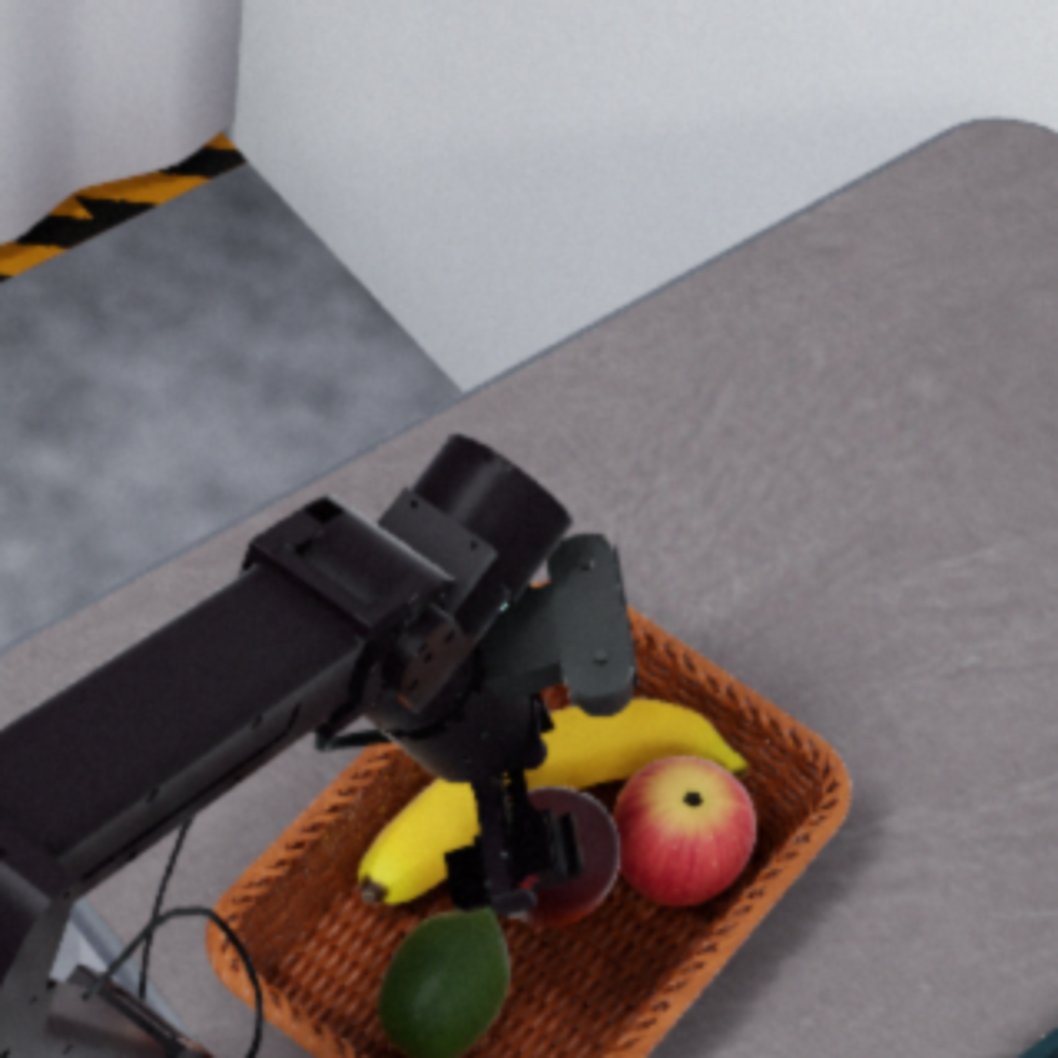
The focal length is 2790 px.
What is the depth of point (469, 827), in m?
1.356
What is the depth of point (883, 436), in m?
1.560
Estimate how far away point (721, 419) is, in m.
1.556
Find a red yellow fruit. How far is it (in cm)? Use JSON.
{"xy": [668, 860], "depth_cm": 132.9}
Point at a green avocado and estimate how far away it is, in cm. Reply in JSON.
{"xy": [439, 956], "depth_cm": 129.2}
